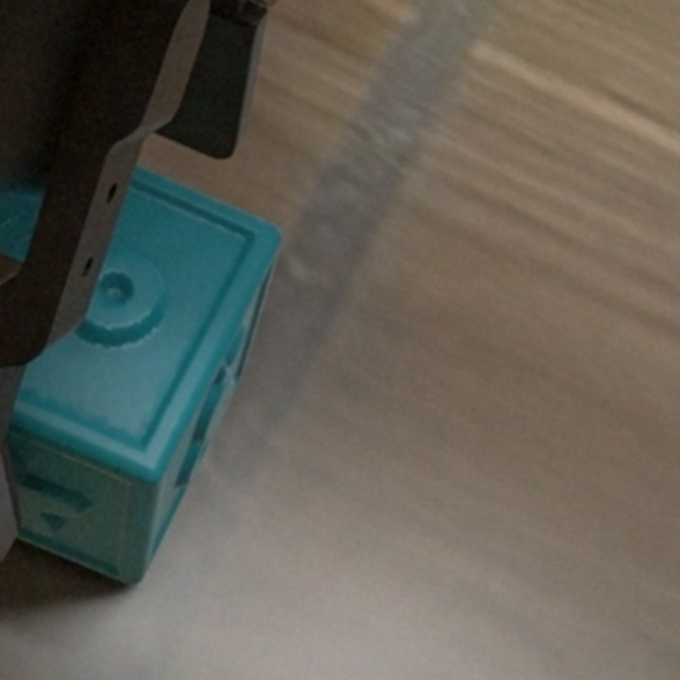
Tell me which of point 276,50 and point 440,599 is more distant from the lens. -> point 276,50
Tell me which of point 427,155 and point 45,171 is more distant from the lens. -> point 427,155
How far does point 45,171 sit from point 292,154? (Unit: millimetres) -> 159
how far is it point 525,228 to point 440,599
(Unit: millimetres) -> 104
